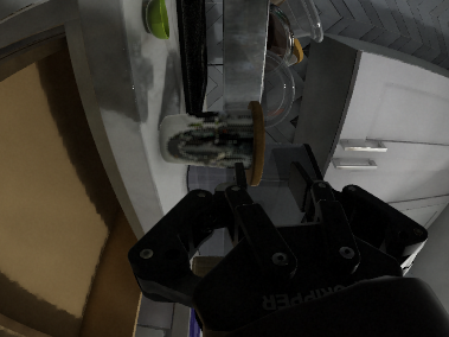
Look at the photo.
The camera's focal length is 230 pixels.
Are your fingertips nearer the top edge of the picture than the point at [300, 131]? No.
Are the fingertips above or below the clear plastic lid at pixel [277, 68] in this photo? Below.
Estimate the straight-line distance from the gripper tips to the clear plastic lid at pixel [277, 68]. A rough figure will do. Approximately 9 in.
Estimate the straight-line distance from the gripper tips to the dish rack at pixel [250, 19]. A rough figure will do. Approximately 9 in.
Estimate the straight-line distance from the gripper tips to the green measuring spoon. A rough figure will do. Approximately 6 in.
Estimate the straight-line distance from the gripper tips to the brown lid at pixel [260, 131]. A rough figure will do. Approximately 2 in.
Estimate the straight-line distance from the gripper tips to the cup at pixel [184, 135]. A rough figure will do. Approximately 4 in.
